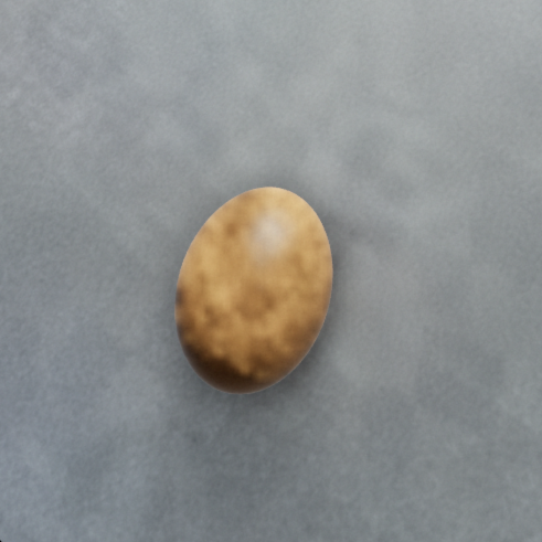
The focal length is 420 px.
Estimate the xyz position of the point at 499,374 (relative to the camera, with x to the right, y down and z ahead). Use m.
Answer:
(0.072, 0.032, 0.130)

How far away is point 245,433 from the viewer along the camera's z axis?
14.2cm

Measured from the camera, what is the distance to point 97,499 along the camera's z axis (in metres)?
0.148

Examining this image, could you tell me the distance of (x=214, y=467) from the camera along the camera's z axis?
0.143 meters

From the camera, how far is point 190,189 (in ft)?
0.506

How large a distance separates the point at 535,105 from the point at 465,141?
0.026m

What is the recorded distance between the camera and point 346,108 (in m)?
0.147

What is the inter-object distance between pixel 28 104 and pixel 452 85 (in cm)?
16.4

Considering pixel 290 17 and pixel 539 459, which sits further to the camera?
pixel 290 17

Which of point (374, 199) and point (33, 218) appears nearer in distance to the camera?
point (374, 199)

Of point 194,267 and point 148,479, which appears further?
point 148,479

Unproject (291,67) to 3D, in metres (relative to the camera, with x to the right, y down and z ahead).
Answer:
(0.008, -0.076, 0.152)

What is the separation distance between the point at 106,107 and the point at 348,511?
0.549 feet

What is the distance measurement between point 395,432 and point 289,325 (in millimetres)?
59

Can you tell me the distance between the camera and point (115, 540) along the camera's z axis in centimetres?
14.6

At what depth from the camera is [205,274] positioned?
0.345ft

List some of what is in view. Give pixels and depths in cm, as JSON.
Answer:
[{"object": "brown egg", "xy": [253, 314], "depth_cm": 10.2}]

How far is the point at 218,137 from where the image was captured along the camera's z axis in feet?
0.507
